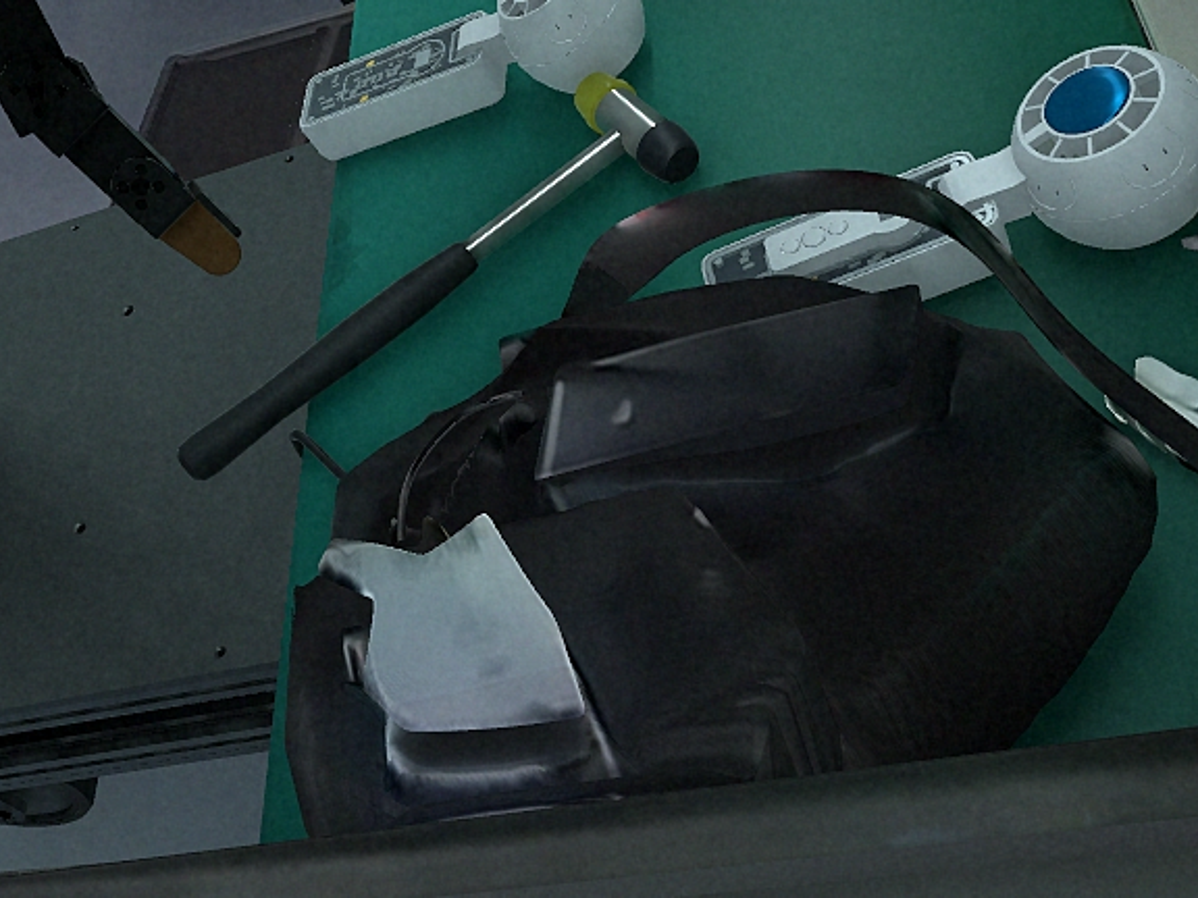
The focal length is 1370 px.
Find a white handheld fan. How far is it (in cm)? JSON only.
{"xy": [373, 82], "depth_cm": 65.8}
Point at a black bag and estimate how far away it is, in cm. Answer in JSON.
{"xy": [795, 535], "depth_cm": 40.0}
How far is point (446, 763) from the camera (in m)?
0.370
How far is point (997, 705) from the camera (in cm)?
35.8
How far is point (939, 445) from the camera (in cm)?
39.7
